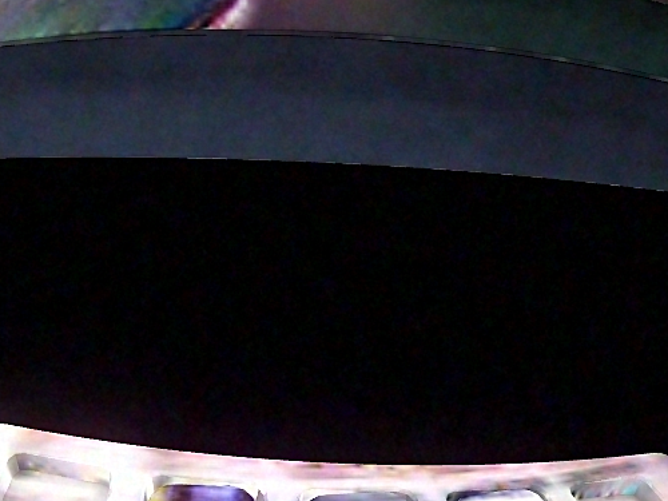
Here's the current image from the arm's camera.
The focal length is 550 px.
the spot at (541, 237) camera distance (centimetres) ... 61.6
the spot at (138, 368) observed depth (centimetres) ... 62.8
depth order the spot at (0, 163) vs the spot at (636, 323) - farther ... spot at (636, 323)
